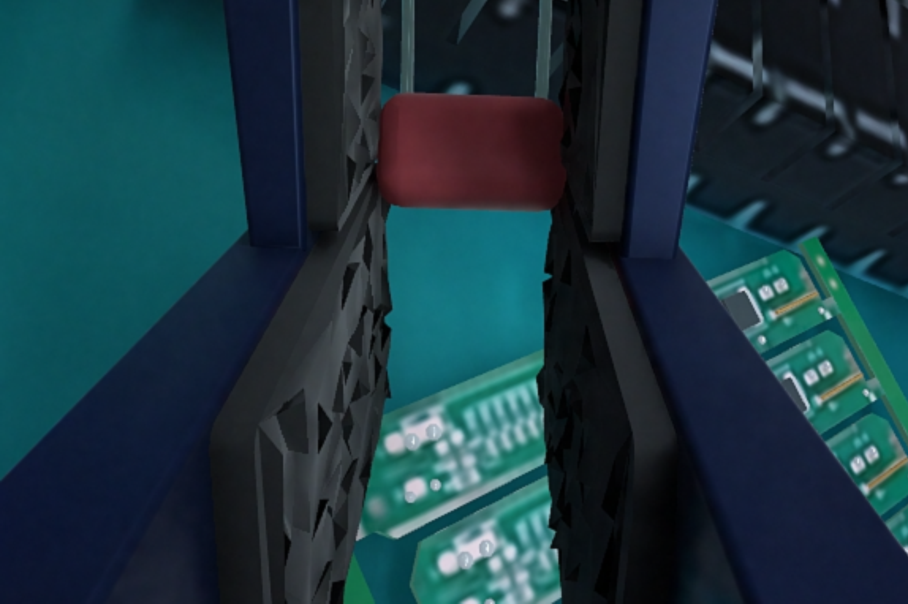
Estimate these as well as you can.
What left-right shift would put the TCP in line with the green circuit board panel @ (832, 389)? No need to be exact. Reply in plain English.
The TCP must translate sideways to align with the green circuit board panel @ (832, 389), by 6 cm right.

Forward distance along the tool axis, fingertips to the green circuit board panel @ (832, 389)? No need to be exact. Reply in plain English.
Projected onto the approach axis, the distance from the fingertips to the green circuit board panel @ (832, 389) comes to 6 cm.

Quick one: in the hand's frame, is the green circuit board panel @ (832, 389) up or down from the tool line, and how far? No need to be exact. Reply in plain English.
To bring the jaws onto the green circuit board panel @ (832, 389) vertically in the wrist view, the gripper should travel 4 cm down.

